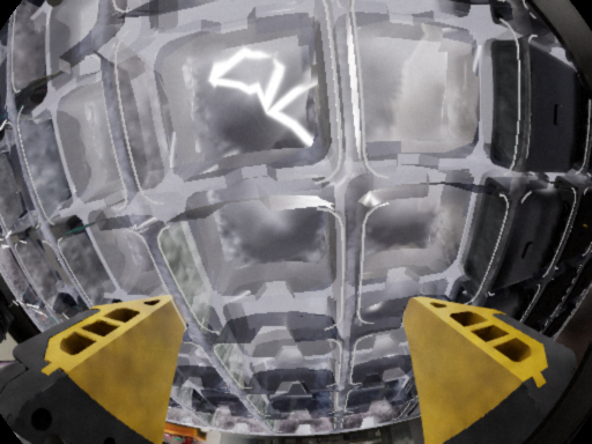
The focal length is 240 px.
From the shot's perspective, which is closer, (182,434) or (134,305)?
(134,305)

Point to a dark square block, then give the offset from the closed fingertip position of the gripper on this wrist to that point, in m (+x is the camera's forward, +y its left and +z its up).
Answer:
(552, 128), offset (-0.044, -0.094, 0.069)

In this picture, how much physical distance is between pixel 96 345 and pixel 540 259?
0.176 m

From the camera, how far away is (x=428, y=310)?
0.074m

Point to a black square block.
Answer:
(541, 231)

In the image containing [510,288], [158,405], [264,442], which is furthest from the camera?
[264,442]

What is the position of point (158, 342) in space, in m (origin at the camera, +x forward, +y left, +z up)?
(0.070, 0.049, -0.043)

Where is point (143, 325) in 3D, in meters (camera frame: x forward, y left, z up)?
(0.063, 0.049, -0.034)

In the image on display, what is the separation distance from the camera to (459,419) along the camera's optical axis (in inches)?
1.70

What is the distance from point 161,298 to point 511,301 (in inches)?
6.62

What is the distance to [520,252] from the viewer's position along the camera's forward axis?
0.235ft

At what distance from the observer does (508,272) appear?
76 mm

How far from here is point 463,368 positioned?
49mm

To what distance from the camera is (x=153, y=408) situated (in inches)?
2.26

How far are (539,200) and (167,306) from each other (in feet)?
0.503

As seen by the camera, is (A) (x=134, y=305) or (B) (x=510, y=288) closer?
(A) (x=134, y=305)

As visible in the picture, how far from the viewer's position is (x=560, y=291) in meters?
0.091

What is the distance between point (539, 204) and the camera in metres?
0.062
